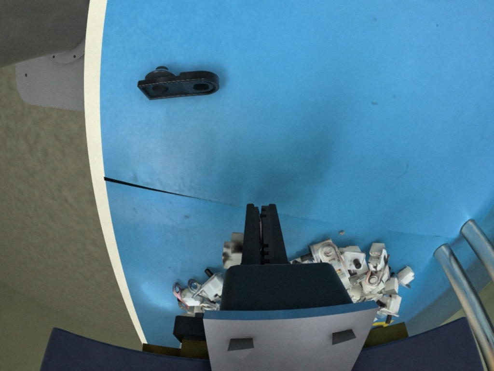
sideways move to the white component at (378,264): Right by 11.5 cm
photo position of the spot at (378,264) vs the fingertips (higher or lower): Lower
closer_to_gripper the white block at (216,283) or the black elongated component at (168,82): The black elongated component
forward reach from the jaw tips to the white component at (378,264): 1.8 cm
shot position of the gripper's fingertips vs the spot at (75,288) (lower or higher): Higher
